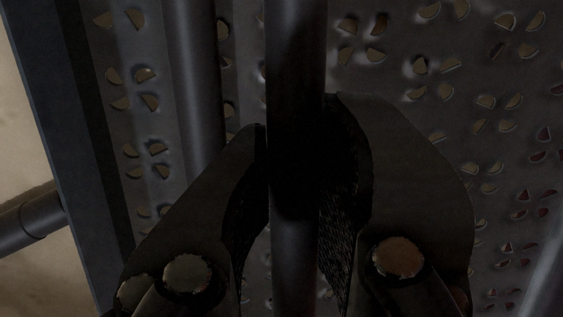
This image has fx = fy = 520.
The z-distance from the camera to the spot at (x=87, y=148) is 15.4 cm.
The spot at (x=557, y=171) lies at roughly 18.0 cm from the camera.
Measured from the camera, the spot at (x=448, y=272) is 9.5 cm away.
